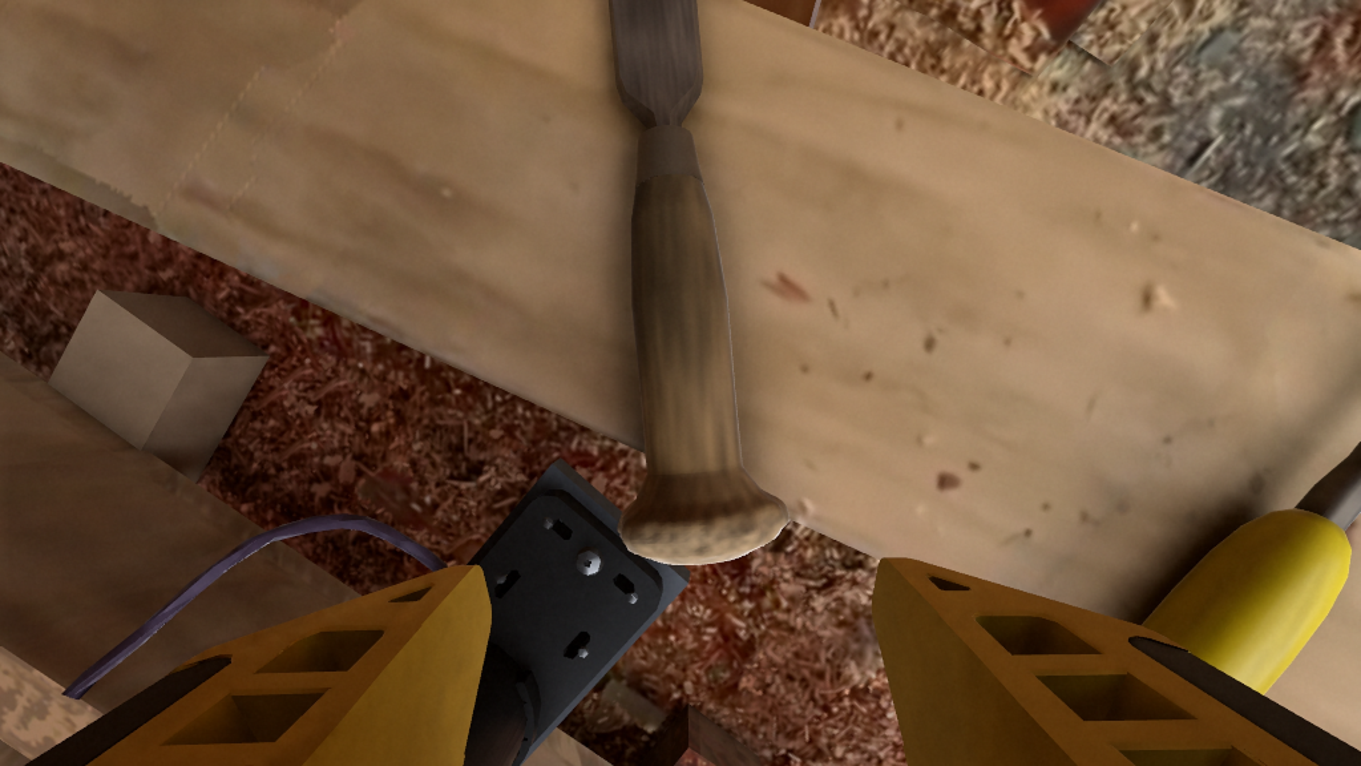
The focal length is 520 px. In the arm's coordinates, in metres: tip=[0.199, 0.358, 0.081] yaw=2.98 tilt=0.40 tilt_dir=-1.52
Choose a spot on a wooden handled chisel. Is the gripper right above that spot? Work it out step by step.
Wooden handled chisel: pixel (687, 406)
Going straight down, the gripper lands at: (696, 495)
Error right in the picture ≈ -0.003 m
Error up in the picture ≈ 0.024 m
Picture right, in the arm's axes = (cos(yaw), sin(yaw)) = (cos(2.98), sin(2.98)) = (-0.987, 0.161)
Picture up, in the arm's axes = (-sin(yaw), cos(yaw)) = (-0.161, -0.987)
Move = error right × picture right + error up × picture up = -0.003 × (-0.987, 0.161) + 0.024 × (-0.161, -0.987) = (-0.001, -0.024) m
Goal = tip + move = (0.199, 0.358) + (-0.001, -0.024) = (0.198, 0.334) m
Distance to move = √((-0.001)² + (-0.024)²) = 0.024 m
Lined up (within 0.02 m)? 0.024 ≥ 0.02, so no
